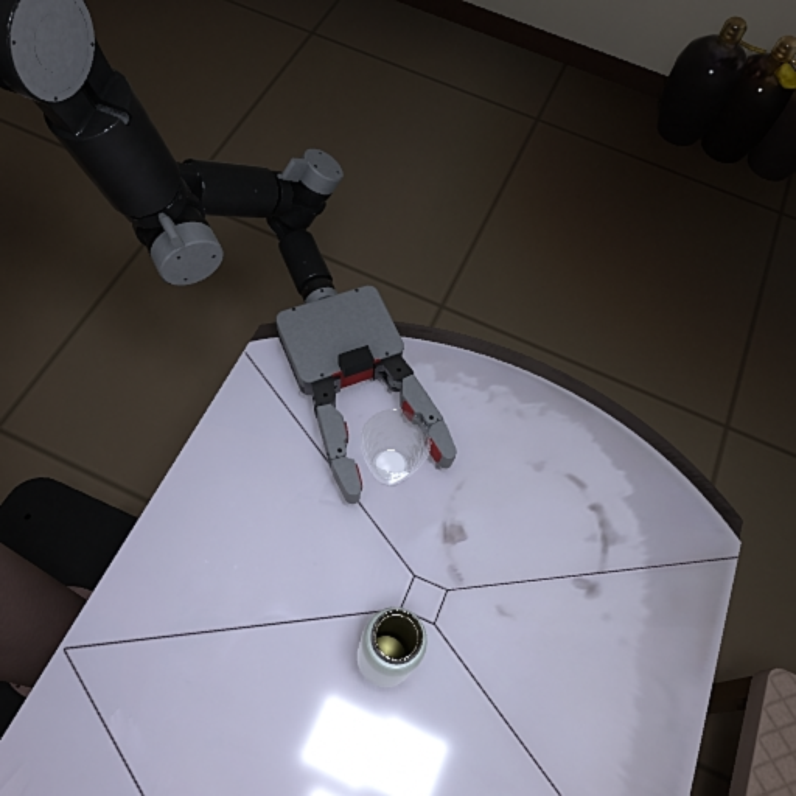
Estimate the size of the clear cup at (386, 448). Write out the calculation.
Actual span: about 8.8 cm
Opposite edges: (365, 463), (424, 423)
Apparent span = sqrt((424 - 365)^2 + (463 - 423)^2) = 71 px
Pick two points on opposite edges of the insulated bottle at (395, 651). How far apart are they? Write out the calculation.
Actual span: about 6.2 cm
Opposite edges: (366, 623), (413, 669)
Apparent span = sqrt((413 - 366)^2 + (669 - 623)^2) = 66 px
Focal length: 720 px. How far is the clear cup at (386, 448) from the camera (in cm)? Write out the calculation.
Distance = focal length * actual span / apparent span = 720 * 8.8 / 71 = 89.2 cm
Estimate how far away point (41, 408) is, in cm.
172.2
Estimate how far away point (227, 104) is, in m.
2.216
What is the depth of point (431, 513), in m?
0.917
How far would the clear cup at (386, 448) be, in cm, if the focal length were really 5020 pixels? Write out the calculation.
Distance = focal length * actual span / apparent span = 5020 * 8.8 / 71 = 622.2 cm
